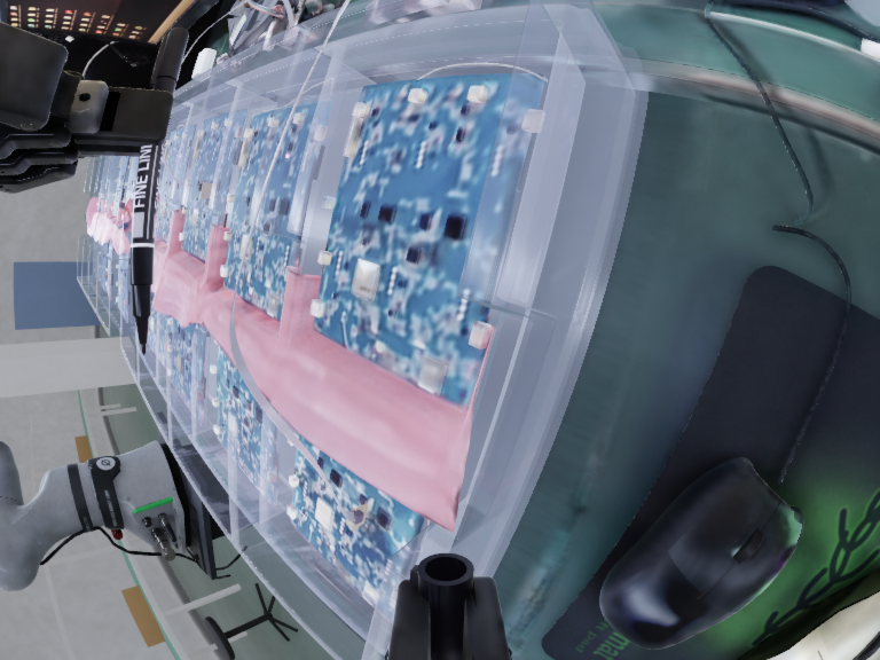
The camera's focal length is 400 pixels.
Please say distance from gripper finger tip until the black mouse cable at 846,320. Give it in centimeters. Looks like 18.1 cm.
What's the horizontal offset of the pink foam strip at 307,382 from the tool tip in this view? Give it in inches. It's 2.9 in to the left.
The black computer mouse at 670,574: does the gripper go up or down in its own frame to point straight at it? Move the gripper down.
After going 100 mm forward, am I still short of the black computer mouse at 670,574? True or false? False
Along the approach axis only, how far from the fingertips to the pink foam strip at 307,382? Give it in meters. Still 0.137 m.
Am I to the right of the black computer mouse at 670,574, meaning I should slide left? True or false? False
